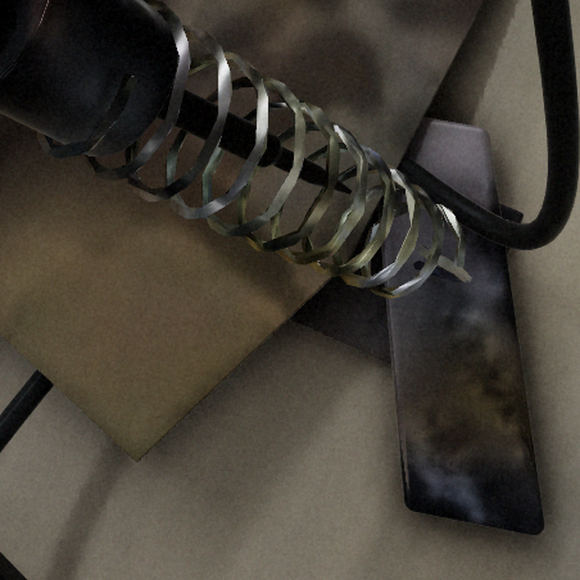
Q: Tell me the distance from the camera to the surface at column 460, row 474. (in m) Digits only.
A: 0.267
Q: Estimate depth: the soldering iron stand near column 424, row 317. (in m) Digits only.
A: 0.269
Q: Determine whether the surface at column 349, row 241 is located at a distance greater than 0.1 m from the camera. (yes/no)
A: Yes.
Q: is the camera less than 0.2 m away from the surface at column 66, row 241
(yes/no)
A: No.
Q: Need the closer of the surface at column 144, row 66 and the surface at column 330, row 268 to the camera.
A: surface at column 144, row 66
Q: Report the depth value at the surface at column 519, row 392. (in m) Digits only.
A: 0.267
